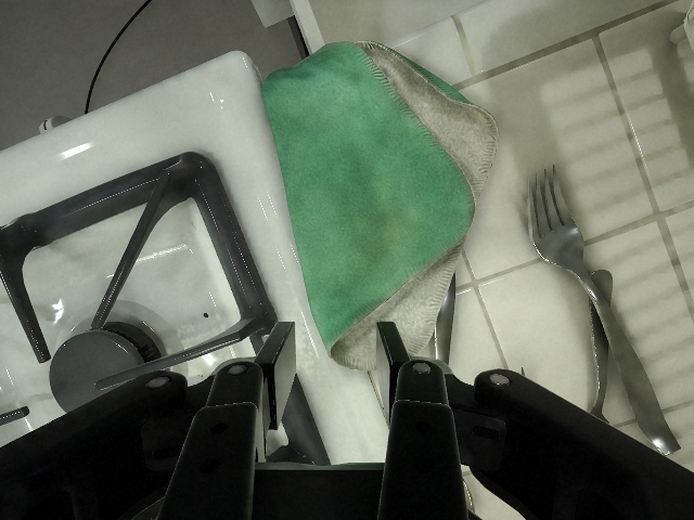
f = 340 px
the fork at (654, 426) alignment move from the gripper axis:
18.6 centimeters right; 7.6 centimeters down
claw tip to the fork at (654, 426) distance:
20.8 centimeters
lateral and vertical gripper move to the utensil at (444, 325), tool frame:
6.1 centimeters right; 1.6 centimeters down
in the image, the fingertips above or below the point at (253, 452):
above
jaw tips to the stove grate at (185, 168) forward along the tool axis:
7.9 centimeters
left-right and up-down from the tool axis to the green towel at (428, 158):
5.1 centimeters right; 7.9 centimeters up
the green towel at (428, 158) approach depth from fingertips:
7.3 centimeters
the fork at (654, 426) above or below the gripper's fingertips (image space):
below
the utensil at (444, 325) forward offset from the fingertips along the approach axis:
6.1 centimeters
